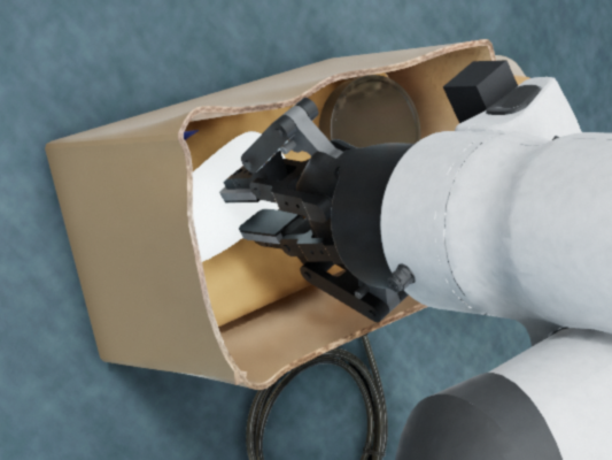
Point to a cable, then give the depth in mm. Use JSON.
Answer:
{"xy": [255, 437], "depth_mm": 1083}

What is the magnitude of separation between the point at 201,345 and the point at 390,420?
0.928ft

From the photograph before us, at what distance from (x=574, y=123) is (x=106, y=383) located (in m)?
0.349

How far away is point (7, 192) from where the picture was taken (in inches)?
38.86

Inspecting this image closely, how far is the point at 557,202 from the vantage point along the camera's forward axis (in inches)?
27.90

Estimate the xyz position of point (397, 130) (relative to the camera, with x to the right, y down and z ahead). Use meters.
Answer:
(0.058, -0.063, 1.052)

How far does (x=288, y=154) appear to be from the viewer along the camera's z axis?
1020mm

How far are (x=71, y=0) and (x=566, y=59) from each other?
415 mm

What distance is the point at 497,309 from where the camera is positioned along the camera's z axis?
2.534 ft

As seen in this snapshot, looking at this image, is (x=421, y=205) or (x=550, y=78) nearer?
(x=421, y=205)

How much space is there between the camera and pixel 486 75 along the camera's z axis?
0.840 metres

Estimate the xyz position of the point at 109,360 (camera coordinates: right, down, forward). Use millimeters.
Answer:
(-120, 79, 1013)

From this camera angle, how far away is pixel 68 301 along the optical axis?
1.010 m

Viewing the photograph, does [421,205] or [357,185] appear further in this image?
[357,185]

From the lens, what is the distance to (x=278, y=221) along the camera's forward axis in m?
0.946

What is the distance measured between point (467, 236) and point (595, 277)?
0.249ft

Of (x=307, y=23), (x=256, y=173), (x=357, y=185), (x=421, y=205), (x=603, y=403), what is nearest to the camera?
(x=603, y=403)

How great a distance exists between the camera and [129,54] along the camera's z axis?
1.035m
